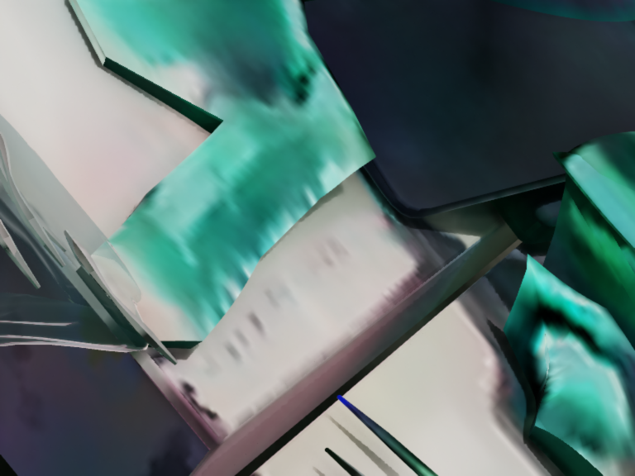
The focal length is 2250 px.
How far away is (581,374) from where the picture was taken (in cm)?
61.6

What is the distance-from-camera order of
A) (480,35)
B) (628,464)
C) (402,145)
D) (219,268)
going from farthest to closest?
(480,35), (402,145), (628,464), (219,268)

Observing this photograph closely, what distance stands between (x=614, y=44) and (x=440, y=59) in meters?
0.089

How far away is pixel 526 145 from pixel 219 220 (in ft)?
0.579

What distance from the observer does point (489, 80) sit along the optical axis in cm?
70.0

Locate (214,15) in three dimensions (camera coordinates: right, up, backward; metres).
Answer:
(-0.028, 0.061, -0.618)

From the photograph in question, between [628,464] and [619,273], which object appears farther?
[619,273]

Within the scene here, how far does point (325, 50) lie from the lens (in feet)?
2.161

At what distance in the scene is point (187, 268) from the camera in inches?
20.20

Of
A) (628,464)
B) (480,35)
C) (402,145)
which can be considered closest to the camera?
(628,464)

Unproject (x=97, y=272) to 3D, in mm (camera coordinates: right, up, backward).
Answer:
(-47, -7, -475)

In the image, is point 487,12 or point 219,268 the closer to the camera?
point 219,268

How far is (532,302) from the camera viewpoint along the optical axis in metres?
0.639

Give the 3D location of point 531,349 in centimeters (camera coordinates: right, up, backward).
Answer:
(6.0, -3.2, -63.6)

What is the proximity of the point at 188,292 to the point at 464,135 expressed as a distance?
191 mm

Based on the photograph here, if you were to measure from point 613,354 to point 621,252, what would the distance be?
45 mm

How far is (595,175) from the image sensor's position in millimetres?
662

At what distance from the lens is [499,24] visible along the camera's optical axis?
719 mm

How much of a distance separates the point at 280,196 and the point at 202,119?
3.1 centimetres

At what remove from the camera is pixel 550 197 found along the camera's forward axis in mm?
706

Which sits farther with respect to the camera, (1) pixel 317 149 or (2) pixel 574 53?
(2) pixel 574 53

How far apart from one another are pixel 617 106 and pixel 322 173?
167mm

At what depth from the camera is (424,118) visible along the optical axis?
0.670 meters
